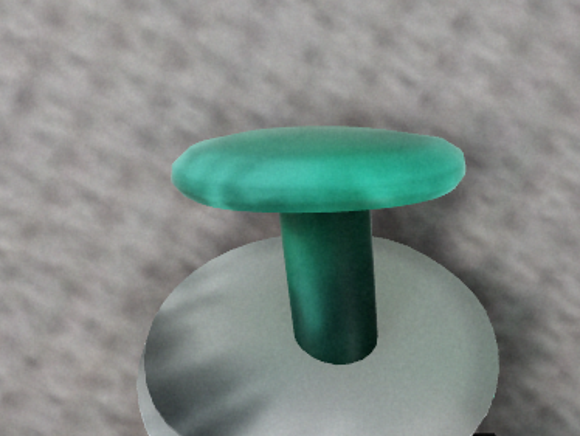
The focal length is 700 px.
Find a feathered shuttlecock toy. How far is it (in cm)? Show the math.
Position in the image: (315, 388)
Endpoints: (141, 358), (486, 415)
Apparent size = sqrt((486 - 141)^2 + (415 - 358)^2) = 350 px
True size ≈ 4.8 cm
Depth = focal length * true size / apparent size = 700 * 4.8 / 350 = 9.6 cm
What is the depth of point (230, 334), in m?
0.10
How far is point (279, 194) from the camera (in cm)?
8.0
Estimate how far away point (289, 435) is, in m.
0.09
